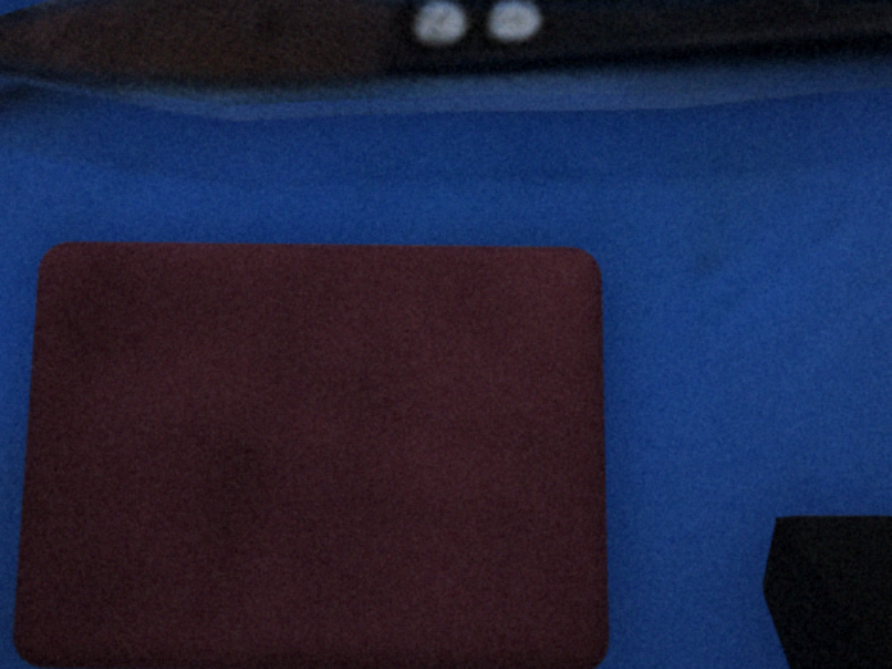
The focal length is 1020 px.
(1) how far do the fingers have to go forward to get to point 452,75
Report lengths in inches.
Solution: about 0.9 inches
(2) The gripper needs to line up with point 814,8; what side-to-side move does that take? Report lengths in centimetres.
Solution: 4.8 centimetres to the right
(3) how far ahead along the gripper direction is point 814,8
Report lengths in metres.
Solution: about 0.021 metres
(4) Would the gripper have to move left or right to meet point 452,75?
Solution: right
